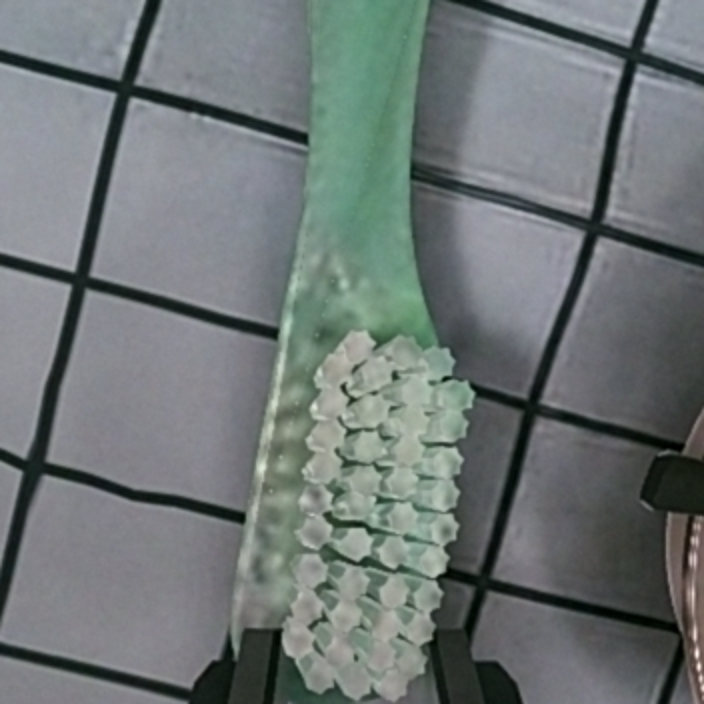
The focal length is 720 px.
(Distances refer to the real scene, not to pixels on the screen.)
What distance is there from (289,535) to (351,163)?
0.210 feet

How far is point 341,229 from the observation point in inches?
4.90

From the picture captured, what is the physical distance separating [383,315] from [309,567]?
0.044 m

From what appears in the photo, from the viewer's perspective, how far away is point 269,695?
0.102 metres

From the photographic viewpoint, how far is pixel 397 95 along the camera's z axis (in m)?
0.126

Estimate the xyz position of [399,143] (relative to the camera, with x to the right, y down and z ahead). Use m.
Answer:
(0.008, -0.035, 0.126)

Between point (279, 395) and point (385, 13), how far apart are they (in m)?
0.065

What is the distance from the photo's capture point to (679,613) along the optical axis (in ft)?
0.456

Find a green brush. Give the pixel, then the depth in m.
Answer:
[337,495], 0.123 m

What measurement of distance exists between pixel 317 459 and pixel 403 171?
51 mm

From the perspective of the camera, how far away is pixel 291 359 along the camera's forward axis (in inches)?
4.85

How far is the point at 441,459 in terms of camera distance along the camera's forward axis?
11.2 centimetres

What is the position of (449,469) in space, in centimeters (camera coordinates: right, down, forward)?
(1.5, 1.9, 11.2)

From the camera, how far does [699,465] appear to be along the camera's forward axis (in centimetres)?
9.8

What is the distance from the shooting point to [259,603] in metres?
0.122
